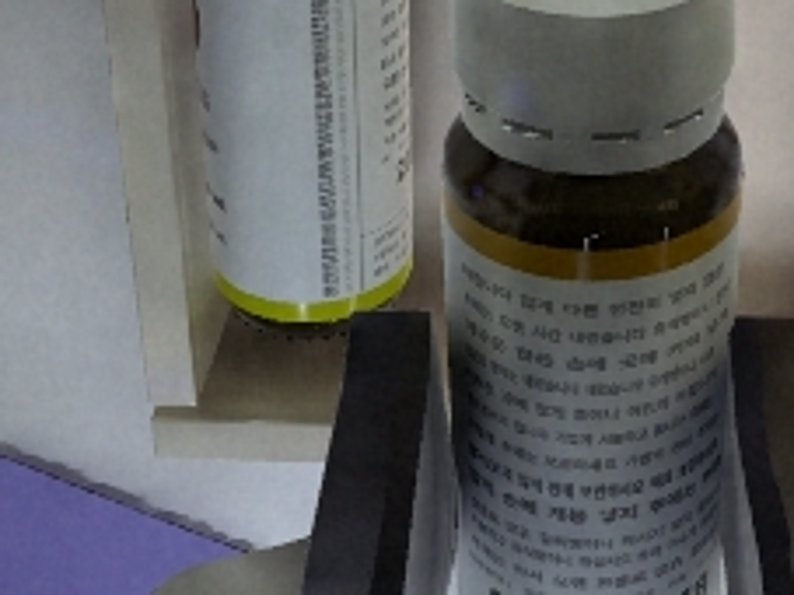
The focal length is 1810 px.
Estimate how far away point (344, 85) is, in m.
0.198
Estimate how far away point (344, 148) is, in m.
0.202
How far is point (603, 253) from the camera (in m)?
0.134
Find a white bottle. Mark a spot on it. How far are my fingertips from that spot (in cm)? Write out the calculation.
Where the fingertips would meet: at (592, 406), depth ≈ 15.5 cm
White bottle: at (292, 113), depth ≈ 19.8 cm
Ahead = object depth - fingertip depth = 19.8 - 15.5 = 4.3 cm
Right of the fingertips ≈ -3.3 cm
Down from the fingertips ≈ -2.4 cm
Total distance = √(ahead² + right² + down²) = √(4.3² + (-3.3)² + (-2.4)²) = 5.9 cm
